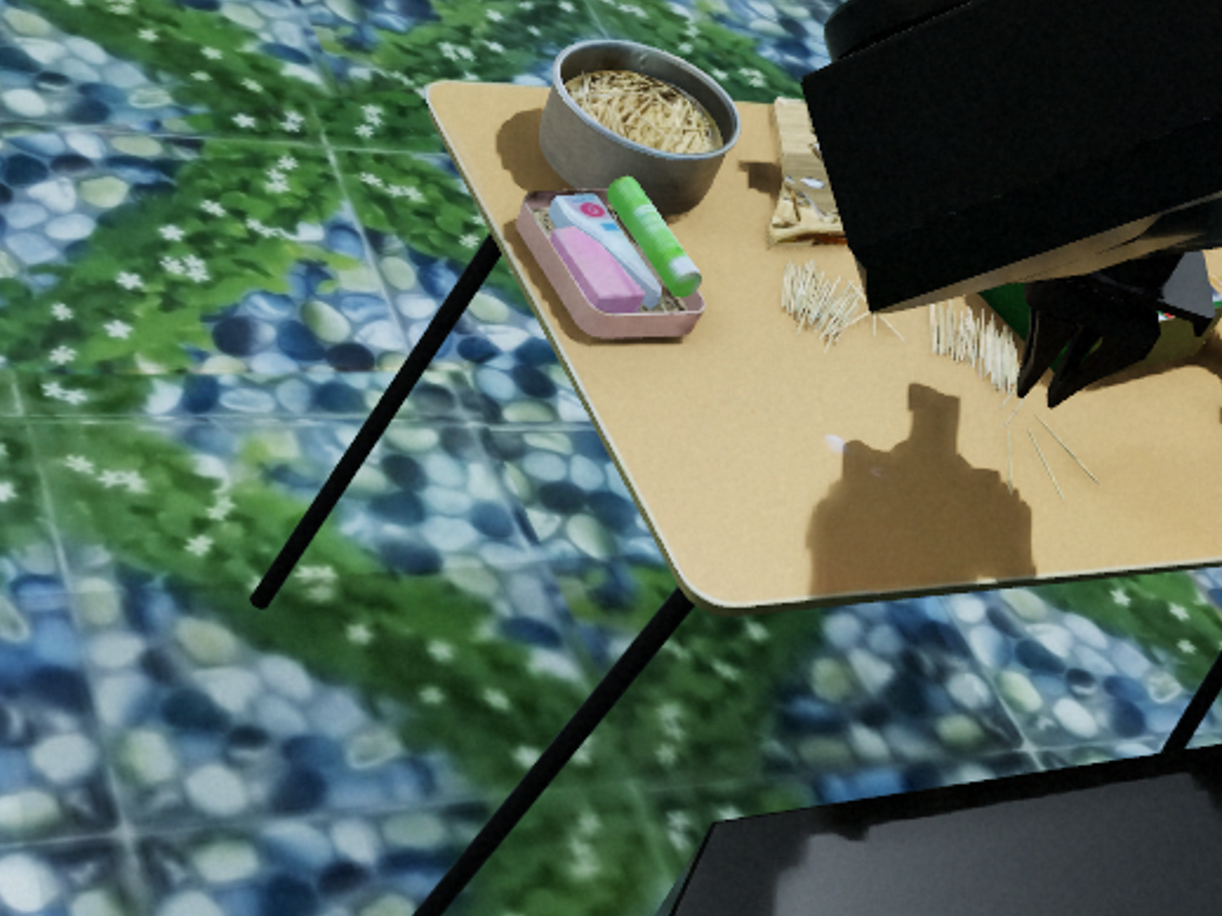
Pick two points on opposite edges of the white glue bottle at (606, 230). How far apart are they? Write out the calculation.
True size ≈ 5.5 cm
Opposite edges: (555, 197), (635, 249)
Apparent size = √((635 - 555)² + (249 - 197)²) = 95 px
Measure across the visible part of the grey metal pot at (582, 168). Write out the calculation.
True size ≈ 10.7 cm
Opposite edges: (548, 97), (725, 152)
Apparent size = √((725 - 548)² + (152 - 97)²) = 185 px
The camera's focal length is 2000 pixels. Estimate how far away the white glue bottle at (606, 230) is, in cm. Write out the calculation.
Depth = focal length × true size / apparent size = 2000 × 5.5 / 95 = 115.8 cm
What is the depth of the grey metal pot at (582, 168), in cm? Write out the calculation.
Depth = focal length × true size / apparent size = 2000 × 10.7 / 185 = 115.7 cm
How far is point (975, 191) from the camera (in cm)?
66.0
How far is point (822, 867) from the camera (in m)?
1.04
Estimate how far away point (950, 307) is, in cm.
120.6
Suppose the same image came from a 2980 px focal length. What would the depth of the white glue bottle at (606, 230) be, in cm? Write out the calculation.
Depth = focal length × true size / apparent size = 2980 × 5.5 / 95 = 172.5 cm
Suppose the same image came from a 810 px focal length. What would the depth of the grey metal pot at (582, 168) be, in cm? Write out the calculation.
Depth = focal length × true size / apparent size = 810 × 10.7 / 185 = 46.8 cm
